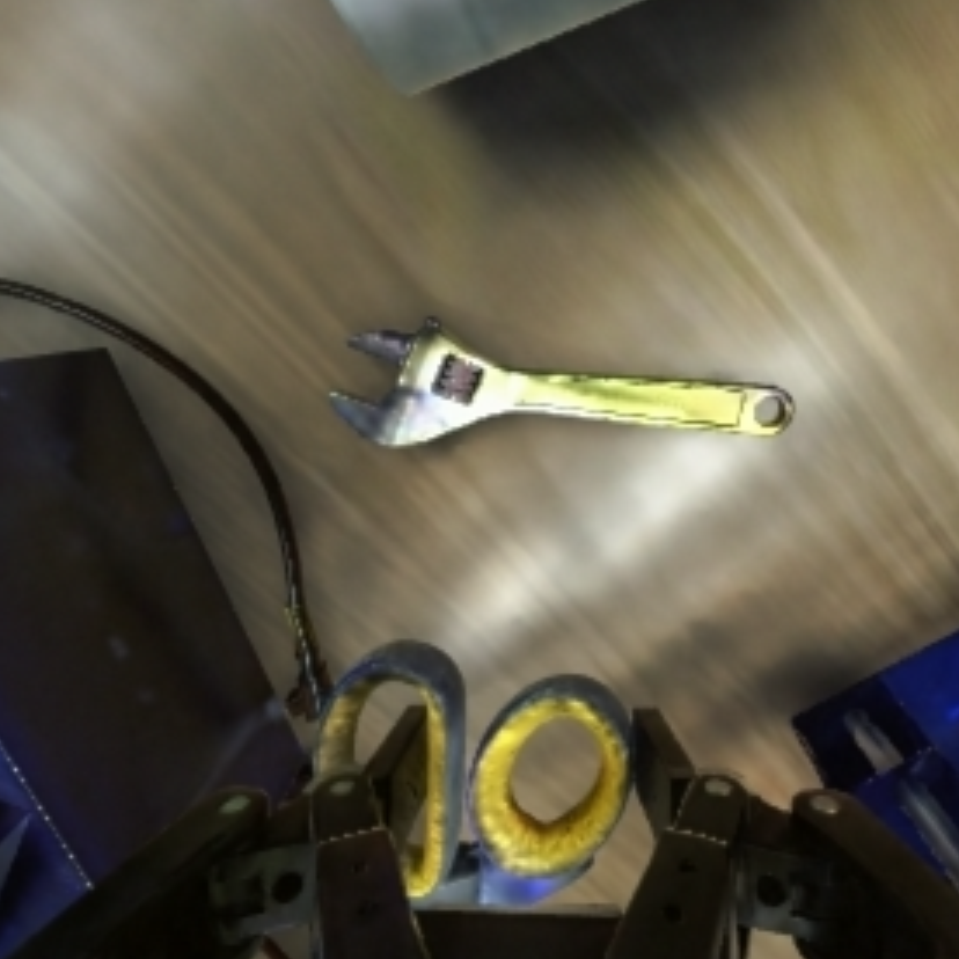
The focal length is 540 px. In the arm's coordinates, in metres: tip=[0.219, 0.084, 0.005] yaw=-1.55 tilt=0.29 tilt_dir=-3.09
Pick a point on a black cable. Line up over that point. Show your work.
Black cable: pixel (317, 679)
Where the gripper would land: (536, 625)
Error right in the picture ≈ -0.081 m
Error up in the picture ≈ -0.015 m
Picture right, in the arm's axes = (cos(yaw), sin(yaw)) = (cos(-1.55), sin(-1.55)) = (0.021, -1.000)
Picture up, in the arm's axes = (-sin(yaw), cos(yaw)) = (1.000, 0.021)
Move = error right · picture right + error up · picture up = -0.081 · (0.021, -1.000) + (-0.015) · (1.000, 0.021) = (-0.017, 0.081) m
New position = tip + move = (0.219, 0.084) + (-0.017, 0.081) = (0.202, 0.165) m
Length of the move = √((-0.017)² + 0.081²) = 0.083 m
Lined up to begin with (within 0.02 m)? 0.083 ≥ 0.02, so no
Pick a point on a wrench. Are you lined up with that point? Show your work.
Wrench: pixel (679, 397)
Where the gripper would land: (536, 625)
Error right in the picture ≈ 0.047 m
Error up in the picture ≈ 0.089 m
Picture right, in the arm's axes = (cos(yaw), sin(yaw)) = (cos(-1.55), sin(-1.55)) = (0.021, -1.000)
Picture up, in the arm's axes = (-sin(yaw), cos(yaw)) = (1.000, 0.021)
Move = error right · picture right + error up · picture up = 0.047 · (0.021, -1.000) + 0.089 · (1.000, 0.021) = (0.090, -0.045) m
New position = tip + move = (0.219, 0.084) + (0.090, -0.045) = (0.309, 0.039) m
Length of the move = √(0.090² + (-0.045)²) = 0.101 m
Lined up (within 0.02 m)? 0.101 ≥ 0.02, so no
